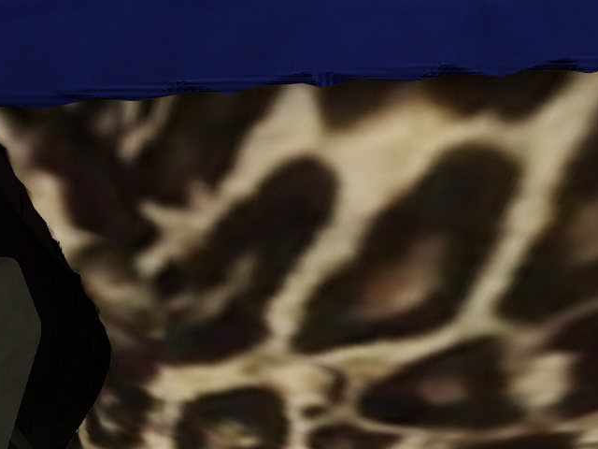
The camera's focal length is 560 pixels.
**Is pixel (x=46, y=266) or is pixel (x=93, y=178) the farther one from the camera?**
Pixel (x=46, y=266), it's more distant.

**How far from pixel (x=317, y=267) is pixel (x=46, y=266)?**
My estimate is 5.9 cm.

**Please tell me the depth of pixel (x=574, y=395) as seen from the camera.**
8.6 cm, roughly.

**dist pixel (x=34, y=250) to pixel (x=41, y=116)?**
Roughly 3.5 cm.

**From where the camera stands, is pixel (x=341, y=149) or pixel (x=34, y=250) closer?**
Pixel (x=341, y=149) is nearer the lens.

